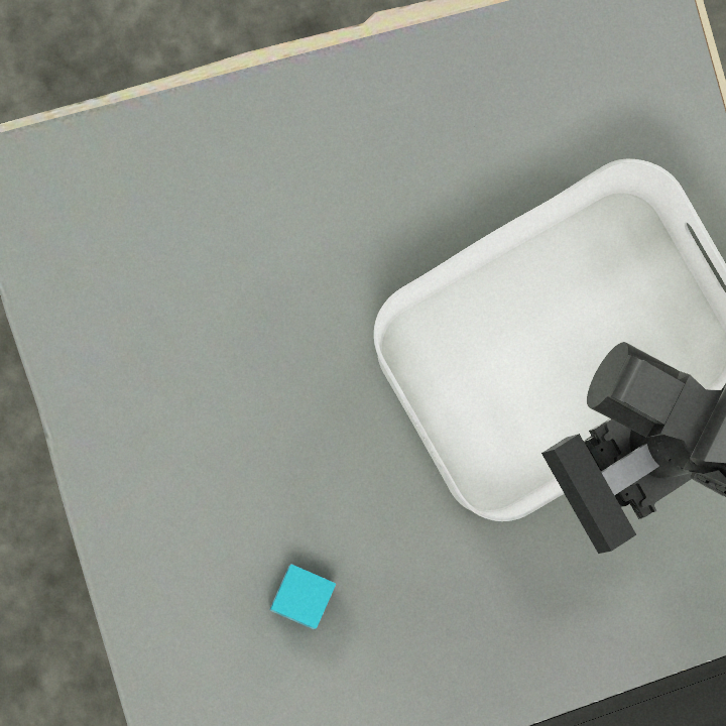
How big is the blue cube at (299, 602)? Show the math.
True size ≈ 4.0 cm
Edges: (292, 619), (313, 573)
Apparent size = √((313 − 292)² + (619 − 573)²) = 51 px
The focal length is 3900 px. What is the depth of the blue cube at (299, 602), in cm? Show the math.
Distance from the camera = focal length × true size ÷ apparent size = 3900 × 4.0 ÷ 51 = 305.9 cm
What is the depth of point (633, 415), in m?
2.94
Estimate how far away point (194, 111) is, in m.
3.19
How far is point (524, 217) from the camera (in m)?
3.12
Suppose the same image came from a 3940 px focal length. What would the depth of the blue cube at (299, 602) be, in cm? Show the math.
Distance from the camera = focal length × true size ÷ apparent size = 3940 × 4.0 ÷ 51 = 309.0 cm
